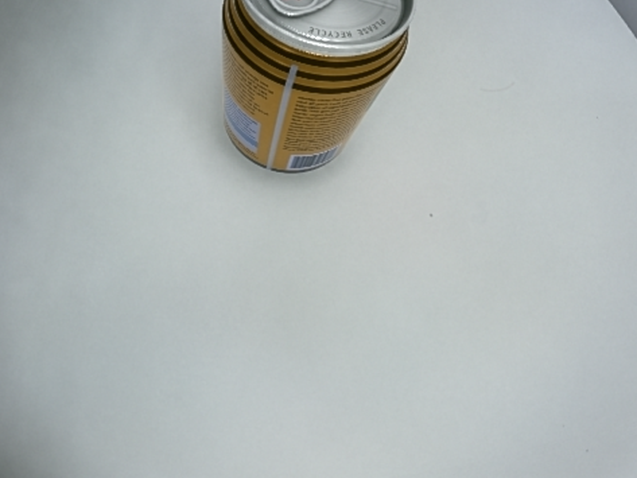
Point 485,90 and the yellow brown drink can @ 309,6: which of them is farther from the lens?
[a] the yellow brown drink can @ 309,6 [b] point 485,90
[b]
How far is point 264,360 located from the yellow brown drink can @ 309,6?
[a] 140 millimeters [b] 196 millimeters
[a]
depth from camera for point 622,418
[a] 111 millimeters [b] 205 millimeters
[b]
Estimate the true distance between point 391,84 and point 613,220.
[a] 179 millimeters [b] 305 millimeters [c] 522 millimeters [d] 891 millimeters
[a]
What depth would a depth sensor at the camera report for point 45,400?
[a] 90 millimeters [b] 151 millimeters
[b]
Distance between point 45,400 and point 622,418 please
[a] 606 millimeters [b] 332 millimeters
[b]
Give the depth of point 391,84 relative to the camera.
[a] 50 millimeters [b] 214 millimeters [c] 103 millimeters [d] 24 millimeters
[b]
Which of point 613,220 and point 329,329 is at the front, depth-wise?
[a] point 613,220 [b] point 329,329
[b]
